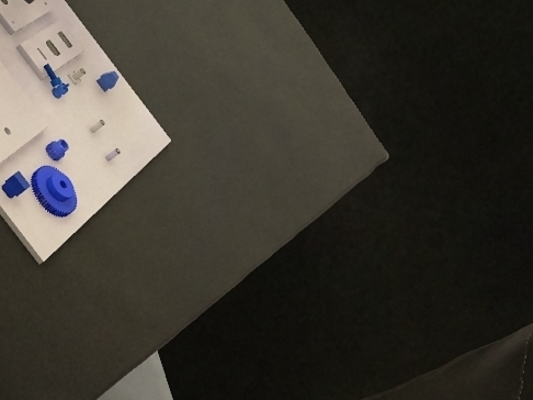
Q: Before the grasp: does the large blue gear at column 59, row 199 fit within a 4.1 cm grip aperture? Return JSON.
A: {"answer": false}
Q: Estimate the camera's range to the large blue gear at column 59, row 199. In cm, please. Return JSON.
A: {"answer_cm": 150}
